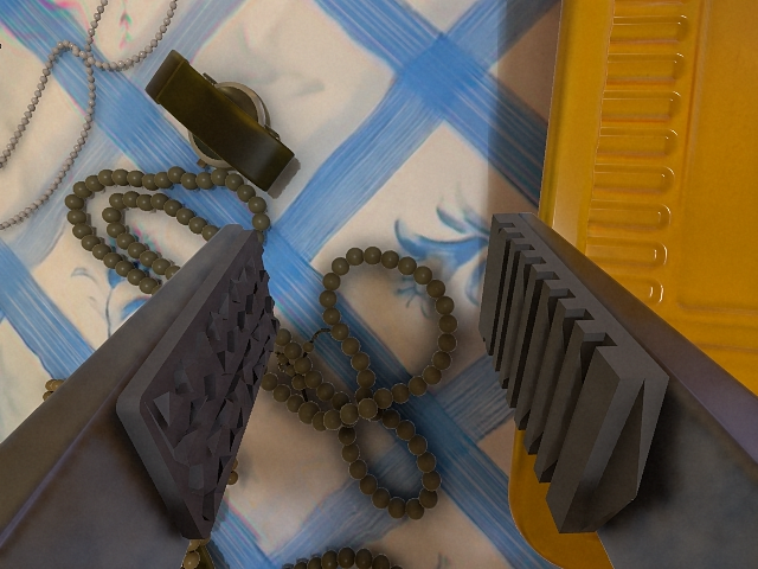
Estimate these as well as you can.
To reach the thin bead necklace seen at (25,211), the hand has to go left.
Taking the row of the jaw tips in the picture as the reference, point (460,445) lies below it.
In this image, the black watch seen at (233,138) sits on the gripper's left.
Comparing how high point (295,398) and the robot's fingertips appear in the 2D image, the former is lower.
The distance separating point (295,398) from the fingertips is 12.8 centimetres.
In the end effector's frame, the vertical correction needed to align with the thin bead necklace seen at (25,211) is 3.7 centimetres down.
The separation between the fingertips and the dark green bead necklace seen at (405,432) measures 11.8 centimetres.
